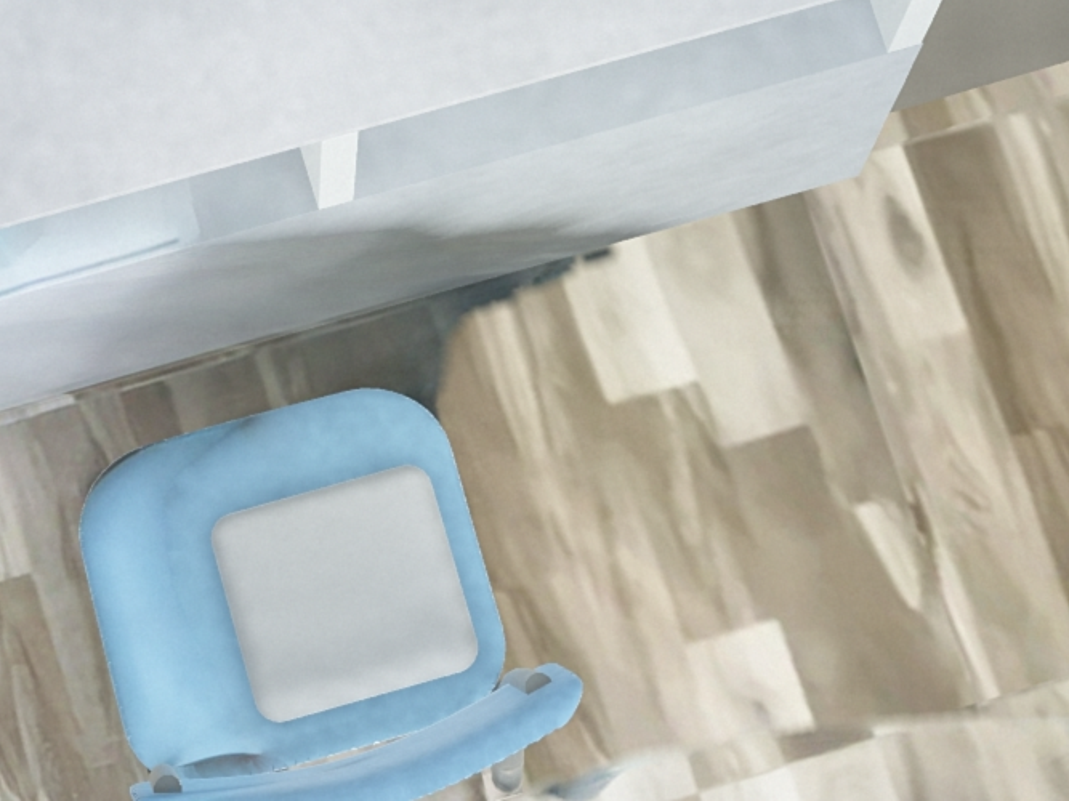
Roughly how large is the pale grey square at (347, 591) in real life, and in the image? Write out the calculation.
Real size ≈ 22.7 cm
Edge pixels: (234, 624), (453, 562)
Apparent size = √((453 - 234)² + (624 - 562)²) = 228 px
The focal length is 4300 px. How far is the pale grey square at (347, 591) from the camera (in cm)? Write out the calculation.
Distance = focal length · real size / apparent size = 4300 · 22.7 / 228 = 428.1 cm
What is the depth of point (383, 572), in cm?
429.3
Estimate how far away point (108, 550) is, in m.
4.341
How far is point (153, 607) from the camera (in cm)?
433.3
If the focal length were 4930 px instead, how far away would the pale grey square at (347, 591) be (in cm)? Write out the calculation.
Distance = focal length · real size / apparent size = 4930 · 22.7 / 228 = 490.8 cm
